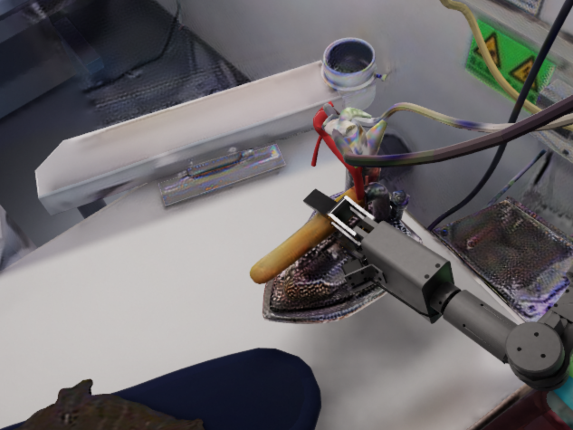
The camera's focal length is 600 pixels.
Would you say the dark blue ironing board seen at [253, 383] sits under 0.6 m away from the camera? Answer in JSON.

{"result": false}

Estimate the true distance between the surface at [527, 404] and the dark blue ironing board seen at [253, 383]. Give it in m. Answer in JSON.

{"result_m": 0.75}

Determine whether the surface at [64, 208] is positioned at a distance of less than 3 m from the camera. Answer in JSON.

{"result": true}

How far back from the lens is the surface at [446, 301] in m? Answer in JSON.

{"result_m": 0.69}

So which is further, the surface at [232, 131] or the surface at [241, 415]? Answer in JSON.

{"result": "surface at [232, 131]"}

